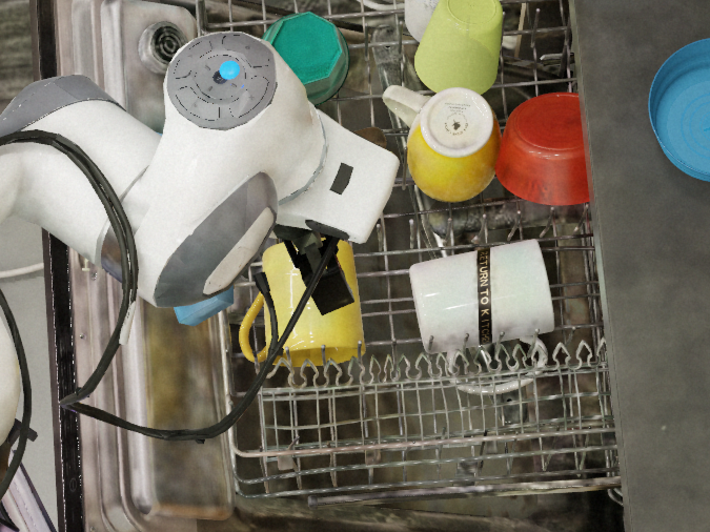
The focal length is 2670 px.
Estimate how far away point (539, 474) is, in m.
2.363
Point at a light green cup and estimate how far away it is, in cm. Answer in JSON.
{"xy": [451, 58], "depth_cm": 238.6}
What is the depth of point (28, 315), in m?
3.072
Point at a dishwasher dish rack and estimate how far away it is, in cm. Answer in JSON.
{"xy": [461, 224], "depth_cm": 247.1}
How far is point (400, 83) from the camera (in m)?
2.524
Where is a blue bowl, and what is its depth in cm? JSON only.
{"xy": [692, 98], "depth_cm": 219.6}
